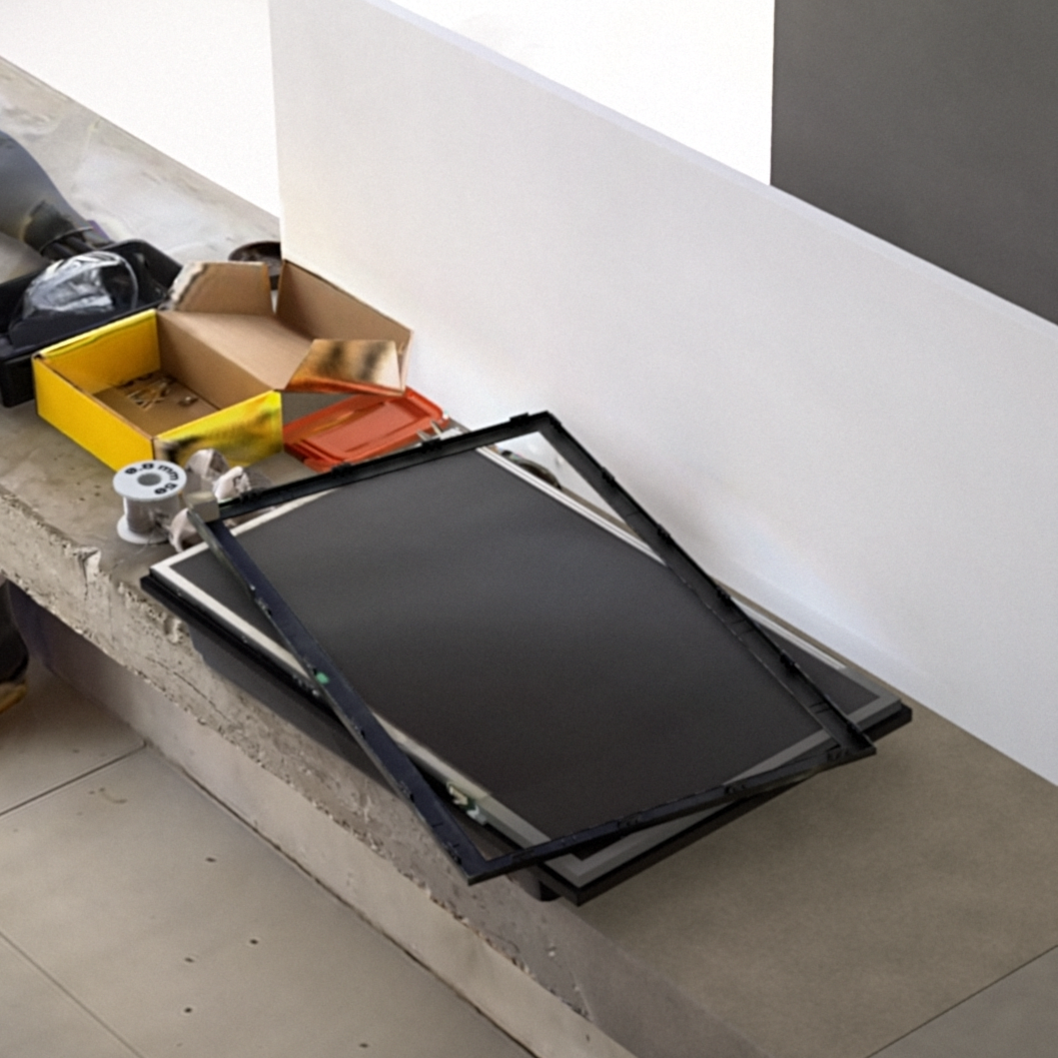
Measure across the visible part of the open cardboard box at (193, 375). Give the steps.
Actual size ≈ 26.7 cm
Endpoints: (66, 435), (357, 298)
Size in pixels = √((357 − 66)² + (435 − 298)²) = 322 px
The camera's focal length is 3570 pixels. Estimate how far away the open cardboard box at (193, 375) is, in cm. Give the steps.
Depth = focal length × actual size ÷ size in pixels = 3570 × 26.7 ÷ 322 = 296.0 cm
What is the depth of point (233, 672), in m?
2.527
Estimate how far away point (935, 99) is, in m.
2.427
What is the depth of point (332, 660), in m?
2.460
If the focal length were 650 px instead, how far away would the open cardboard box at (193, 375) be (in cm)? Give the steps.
Depth = focal length × actual size ÷ size in pixels = 650 × 26.7 ÷ 322 = 53.9 cm
